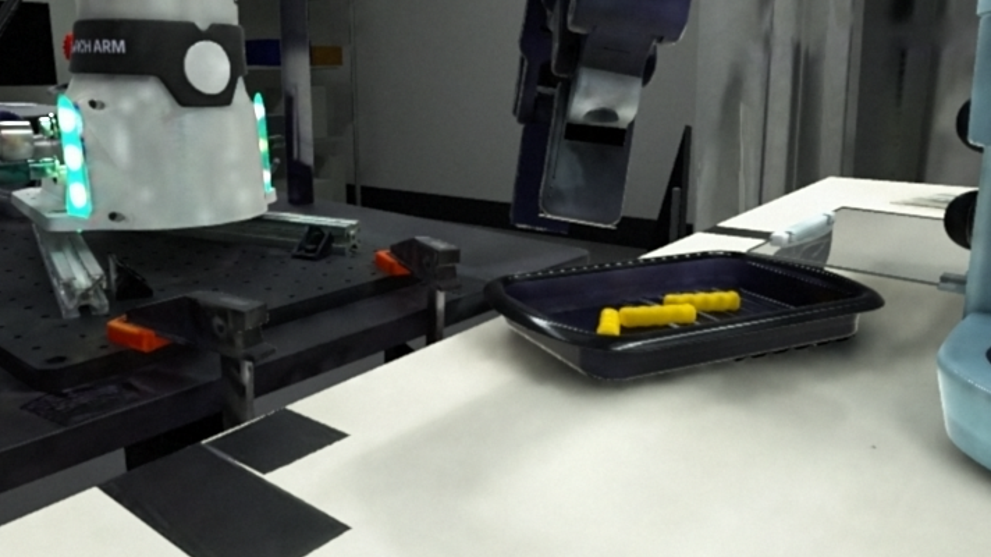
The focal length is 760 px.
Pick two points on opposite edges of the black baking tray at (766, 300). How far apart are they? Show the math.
True size ≈ 23.5 cm
Edge pixels: (517, 332), (873, 290)
Size in pixels = √((873 - 517)² + (332 - 290)²) = 358 px
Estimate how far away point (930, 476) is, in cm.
32.9
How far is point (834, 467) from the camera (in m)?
0.34
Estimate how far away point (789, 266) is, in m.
0.57
